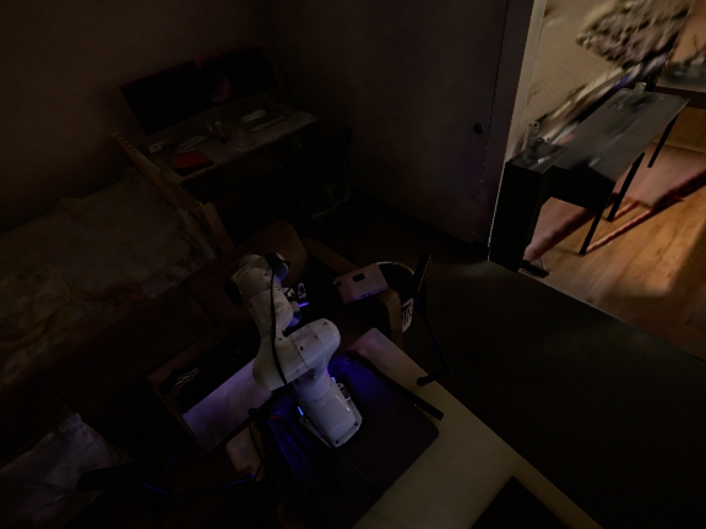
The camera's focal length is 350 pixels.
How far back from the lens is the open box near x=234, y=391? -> 1.4 metres
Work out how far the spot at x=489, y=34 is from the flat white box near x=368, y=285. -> 1.4 metres
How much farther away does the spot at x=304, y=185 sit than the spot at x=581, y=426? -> 0.6 metres
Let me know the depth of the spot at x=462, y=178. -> 2.4 metres
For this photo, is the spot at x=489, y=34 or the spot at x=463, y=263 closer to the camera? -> the spot at x=489, y=34
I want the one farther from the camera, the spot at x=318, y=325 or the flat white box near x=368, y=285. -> the flat white box near x=368, y=285
